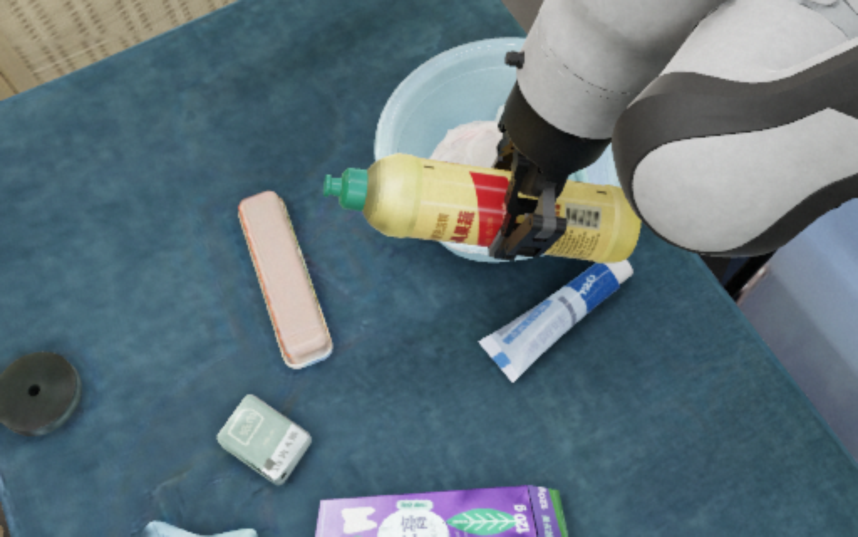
(1) What distance is the dark grey disc from the camera at? (in millimeters) Answer in a sentence.
Solution: The camera is 909 millimeters from the dark grey disc.
(2) Distance of the pink case seen at (260, 215) relative to the dark grey disc seen at (64, 390)? (in millimeters) Answer in a sentence.
Solution: It's about 256 millimeters.
(3) Set the gripper width for the pink case seen at (260, 215): how wide is it? (in millimeters) Answer in a sentence.
Solution: I'd put it at 43 millimeters.
(4) Tell me the distance from the viewpoint to the yellow bottle seen at (428, 207). (in millimeters) Tell me briefly.
Solution: Around 692 millimeters.
